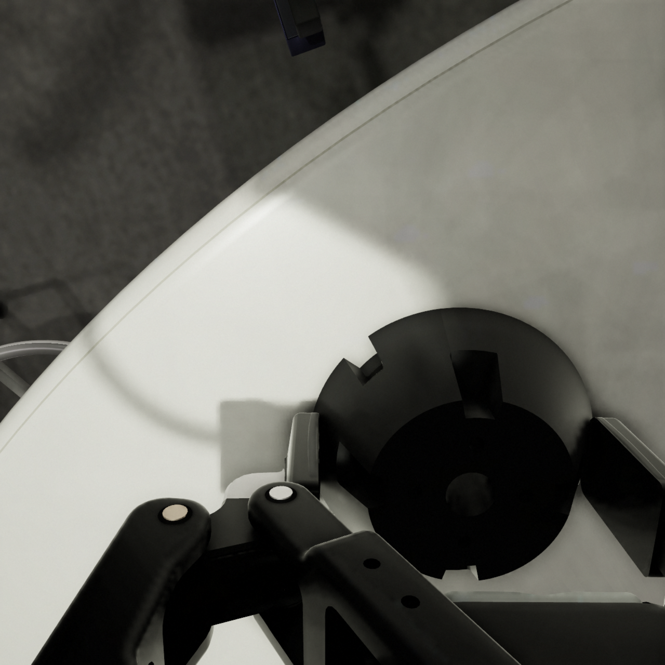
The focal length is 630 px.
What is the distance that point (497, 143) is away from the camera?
0.142 m

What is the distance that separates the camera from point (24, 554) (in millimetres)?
174

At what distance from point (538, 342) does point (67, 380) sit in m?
0.117

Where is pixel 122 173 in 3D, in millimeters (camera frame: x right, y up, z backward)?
(-394, 298, -1180)

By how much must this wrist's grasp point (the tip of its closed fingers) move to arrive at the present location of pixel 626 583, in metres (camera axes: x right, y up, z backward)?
(0.053, -0.043, -0.009)

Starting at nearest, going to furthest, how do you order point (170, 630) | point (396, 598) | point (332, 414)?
point (396, 598)
point (170, 630)
point (332, 414)

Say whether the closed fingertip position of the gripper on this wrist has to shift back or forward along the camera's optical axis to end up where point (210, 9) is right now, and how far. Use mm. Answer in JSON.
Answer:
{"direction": "forward", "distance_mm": 928}

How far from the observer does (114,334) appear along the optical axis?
155mm

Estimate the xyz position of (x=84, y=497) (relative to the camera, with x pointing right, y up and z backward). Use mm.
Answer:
(-66, -44, -168)

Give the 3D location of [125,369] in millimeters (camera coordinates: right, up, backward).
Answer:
(-52, -9, -157)

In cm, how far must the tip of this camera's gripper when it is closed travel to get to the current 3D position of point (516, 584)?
4.9

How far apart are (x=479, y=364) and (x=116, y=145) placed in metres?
1.163

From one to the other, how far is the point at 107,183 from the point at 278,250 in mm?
1145

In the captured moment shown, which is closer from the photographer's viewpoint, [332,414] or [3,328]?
[332,414]

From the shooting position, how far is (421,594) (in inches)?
3.30

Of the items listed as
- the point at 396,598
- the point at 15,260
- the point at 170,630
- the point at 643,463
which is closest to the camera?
the point at 396,598

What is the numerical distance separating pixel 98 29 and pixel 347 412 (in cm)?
117.9

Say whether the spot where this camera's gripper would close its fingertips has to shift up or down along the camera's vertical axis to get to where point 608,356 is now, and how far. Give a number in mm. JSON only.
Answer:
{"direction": "up", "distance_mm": 22}

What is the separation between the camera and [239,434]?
16.3cm

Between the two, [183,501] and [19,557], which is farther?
[19,557]

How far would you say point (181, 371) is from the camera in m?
0.158

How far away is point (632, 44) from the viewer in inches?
5.35

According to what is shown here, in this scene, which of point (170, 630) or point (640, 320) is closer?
point (170, 630)

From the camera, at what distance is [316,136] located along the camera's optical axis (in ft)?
0.470

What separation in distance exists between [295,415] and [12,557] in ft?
0.301

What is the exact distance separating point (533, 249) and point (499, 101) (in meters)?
0.035

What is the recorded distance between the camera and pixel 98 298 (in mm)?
1252
